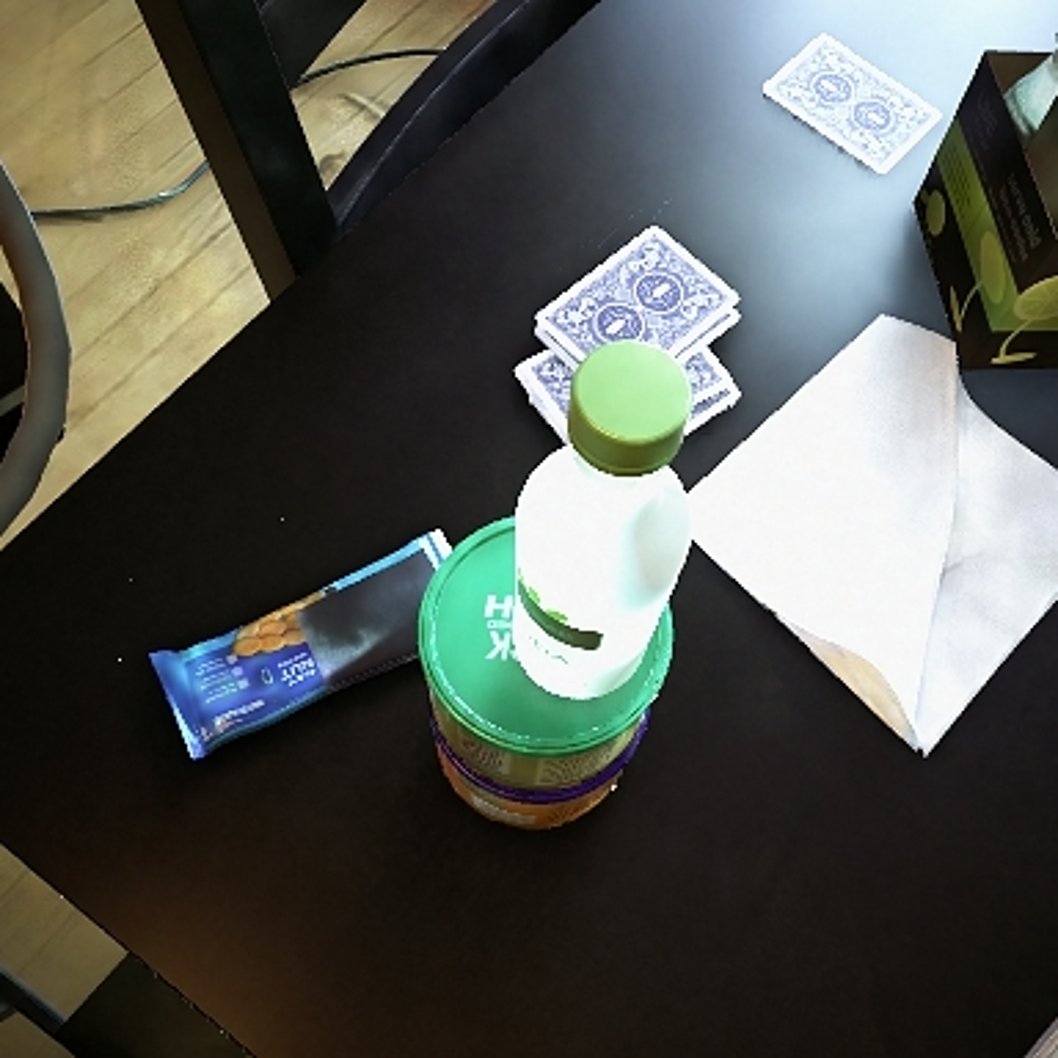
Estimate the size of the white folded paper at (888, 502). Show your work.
Physical size ≈ 16.0 cm
Edges: (785, 404), (1026, 633)
Apparent size = √((1026 - 785)² + (633 - 404)²) = 332 px
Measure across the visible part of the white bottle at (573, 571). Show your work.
Physical size ≈ 4.3 cm
Edges: (515, 559), (671, 591)
Apparent size = √((671 - 515)² + (591 - 559)²) = 159 px
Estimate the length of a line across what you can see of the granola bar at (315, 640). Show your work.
Physical size ≈ 4.4 cm
Edges: (298, 600), (337, 691)
Apparent size = √((337 - 298)² + (691 - 600)²) = 99 px
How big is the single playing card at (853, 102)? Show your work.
Physical size ≈ 8.8 cm
Edges: (792, 60), (914, 145)
Apparent size = √((914 - 792)² + (145 - 60)²) = 149 px
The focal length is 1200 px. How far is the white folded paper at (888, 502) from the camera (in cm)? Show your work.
Depth = focal length · physical size / apparent size = 1200 · 16.0 / 332 = 57.8 cm
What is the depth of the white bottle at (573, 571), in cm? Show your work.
Depth = focal length · physical size / apparent size = 1200 · 4.3 / 159 = 32.5 cm
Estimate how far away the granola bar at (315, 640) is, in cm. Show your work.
Depth = focal length · physical size / apparent size = 1200 · 4.4 / 99 = 53.3 cm
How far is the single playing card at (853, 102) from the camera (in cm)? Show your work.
Depth = focal length · physical size / apparent size = 1200 · 8.8 / 149 = 70.9 cm
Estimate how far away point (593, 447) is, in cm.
26.1
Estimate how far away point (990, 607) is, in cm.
56.9
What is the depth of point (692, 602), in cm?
55.6
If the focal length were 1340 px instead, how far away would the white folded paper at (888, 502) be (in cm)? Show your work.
Depth = focal length · physical size / apparent size = 1340 · 16.0 / 332 = 64.6 cm
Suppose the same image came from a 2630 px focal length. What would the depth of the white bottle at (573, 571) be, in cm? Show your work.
Depth = focal length · physical size / apparent size = 2630 · 4.3 / 159 = 71.1 cm
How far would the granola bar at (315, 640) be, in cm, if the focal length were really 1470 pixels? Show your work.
Depth = focal length · physical size / apparent size = 1470 · 4.4 / 99 = 65.3 cm
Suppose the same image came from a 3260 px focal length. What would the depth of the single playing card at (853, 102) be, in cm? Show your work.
Depth = focal length · physical size / apparent size = 3260 · 8.8 / 149 = 192.5 cm
